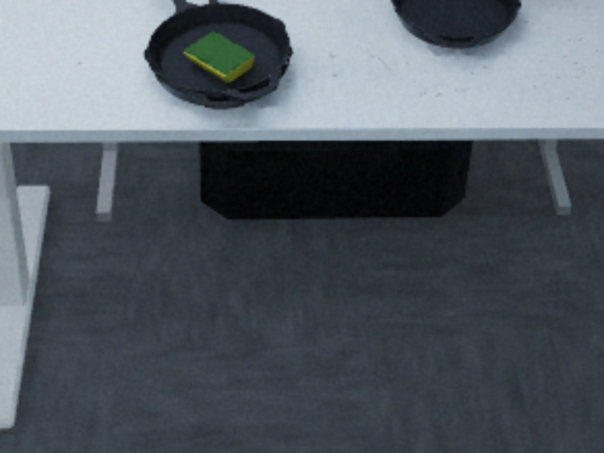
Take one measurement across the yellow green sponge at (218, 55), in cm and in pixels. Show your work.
Actual size: about 9.3 cm
Endpoints: (196, 43), (245, 70)
Apparent size = sqrt((245 - 196)^2 + (70 - 43)^2) = 56 px
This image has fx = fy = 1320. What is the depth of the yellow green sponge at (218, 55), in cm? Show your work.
Depth = focal length * actual size / apparent size = 1320 * 9.3 / 56 = 219.2 cm
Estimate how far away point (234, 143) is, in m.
2.845
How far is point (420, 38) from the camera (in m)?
2.241
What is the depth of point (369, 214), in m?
3.011
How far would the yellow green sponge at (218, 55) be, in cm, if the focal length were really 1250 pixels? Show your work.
Depth = focal length * actual size / apparent size = 1250 * 9.3 / 56 = 207.6 cm
